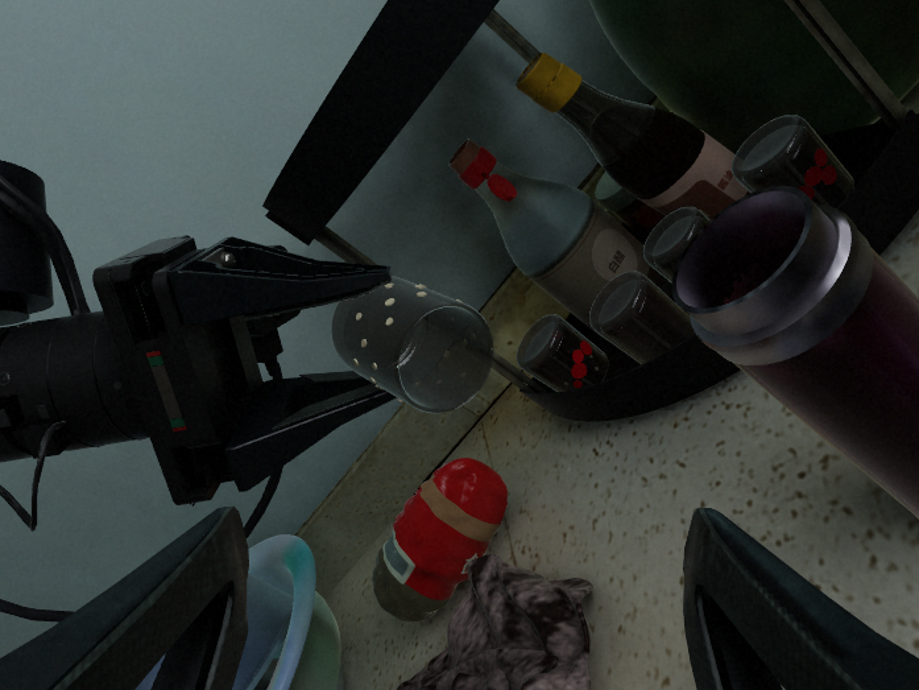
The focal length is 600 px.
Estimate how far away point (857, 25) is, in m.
0.386
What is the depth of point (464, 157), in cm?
47.0
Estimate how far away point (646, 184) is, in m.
0.432
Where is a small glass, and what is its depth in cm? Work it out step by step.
Position in the image: (435, 346)
Edge pixels: (335, 309), (487, 376)
Size in the image = √((487 − 335)² + (376 − 309)²) = 166 px
Actual size ≈ 7.1 cm
Distance from the camera = focal length × actual size ÷ size in the image = 600 × 7.1 ÷ 166 = 25.7 cm
